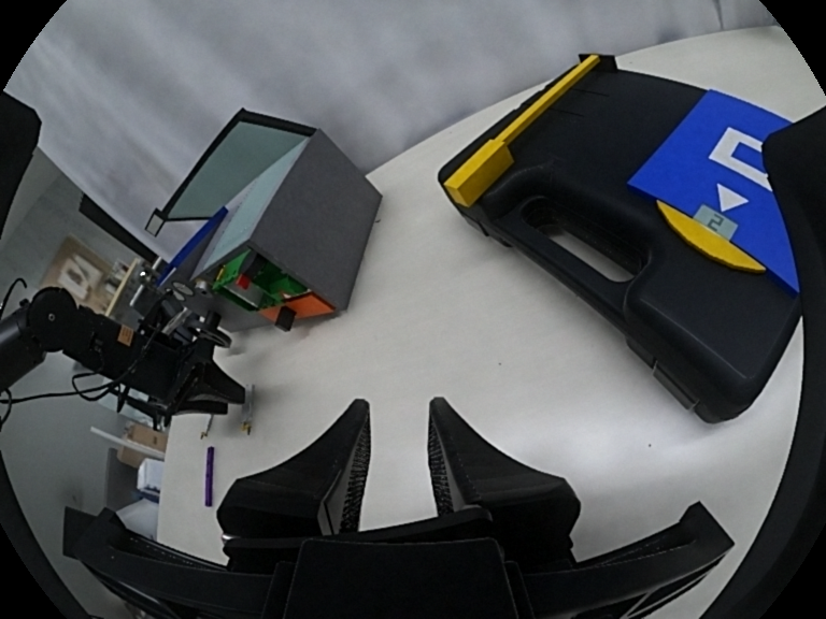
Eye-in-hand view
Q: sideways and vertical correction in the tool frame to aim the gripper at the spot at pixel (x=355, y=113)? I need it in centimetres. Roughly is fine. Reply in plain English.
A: Aligning the claw with the spot at pixel (x=355, y=113) in the gripper frame takes 6 centimeters left and 24 centimeters up.
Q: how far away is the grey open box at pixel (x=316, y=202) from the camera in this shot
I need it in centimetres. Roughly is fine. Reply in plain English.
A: From the lens, the grey open box is about 30 centimeters away.
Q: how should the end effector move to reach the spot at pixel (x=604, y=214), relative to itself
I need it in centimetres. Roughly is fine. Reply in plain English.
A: I can touch the spot at pixel (x=604, y=214) with my fingertips by moving 11 centimeters right, 8 centimeters up and 5 centimeters forward.
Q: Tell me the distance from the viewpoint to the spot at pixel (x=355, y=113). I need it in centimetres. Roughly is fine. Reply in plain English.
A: The spot at pixel (x=355, y=113) has a depth from the camera of 38 centimeters.
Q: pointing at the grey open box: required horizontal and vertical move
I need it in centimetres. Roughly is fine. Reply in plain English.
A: Lining the jaws up with the grey open box requires a translation of 8 centimeters left and 10 centimeters up.
